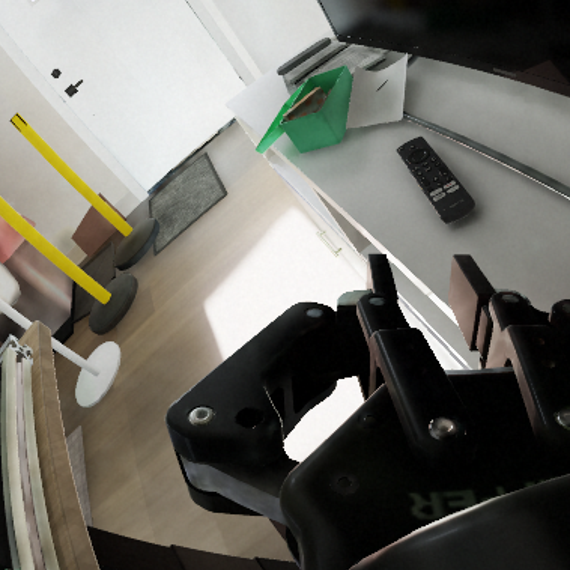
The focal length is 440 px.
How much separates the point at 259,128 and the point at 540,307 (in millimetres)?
673

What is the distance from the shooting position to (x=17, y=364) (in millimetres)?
487

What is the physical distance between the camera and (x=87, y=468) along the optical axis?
1533mm

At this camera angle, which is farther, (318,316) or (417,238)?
(417,238)

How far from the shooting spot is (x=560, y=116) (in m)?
0.41

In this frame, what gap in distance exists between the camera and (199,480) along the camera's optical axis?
85 millimetres

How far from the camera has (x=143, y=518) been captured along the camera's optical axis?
1228 millimetres

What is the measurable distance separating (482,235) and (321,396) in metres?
0.32

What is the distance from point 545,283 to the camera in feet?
1.03

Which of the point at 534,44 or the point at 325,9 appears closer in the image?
the point at 534,44

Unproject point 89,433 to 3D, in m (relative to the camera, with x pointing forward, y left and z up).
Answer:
(1.656, 0.833, -0.611)

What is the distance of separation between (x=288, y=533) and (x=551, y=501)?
57 mm

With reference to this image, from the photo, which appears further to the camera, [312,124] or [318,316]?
[312,124]

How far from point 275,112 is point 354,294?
78.9 cm

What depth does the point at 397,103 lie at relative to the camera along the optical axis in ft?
1.90

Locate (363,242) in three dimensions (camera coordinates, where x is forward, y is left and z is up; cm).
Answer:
(75.2, -13.5, 7.3)

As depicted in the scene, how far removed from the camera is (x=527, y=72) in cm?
39.9
